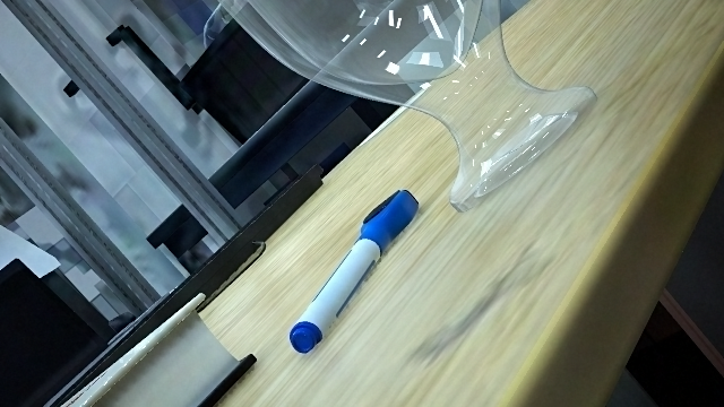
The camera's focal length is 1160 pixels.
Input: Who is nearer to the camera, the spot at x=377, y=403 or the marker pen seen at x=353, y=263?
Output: spot at x=377, y=403
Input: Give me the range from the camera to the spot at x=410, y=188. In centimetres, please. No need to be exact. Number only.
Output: 55
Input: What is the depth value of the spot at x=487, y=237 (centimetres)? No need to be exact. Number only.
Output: 30
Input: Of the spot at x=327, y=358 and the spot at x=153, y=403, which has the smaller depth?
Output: spot at x=327, y=358
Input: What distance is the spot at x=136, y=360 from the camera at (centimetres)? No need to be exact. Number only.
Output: 38
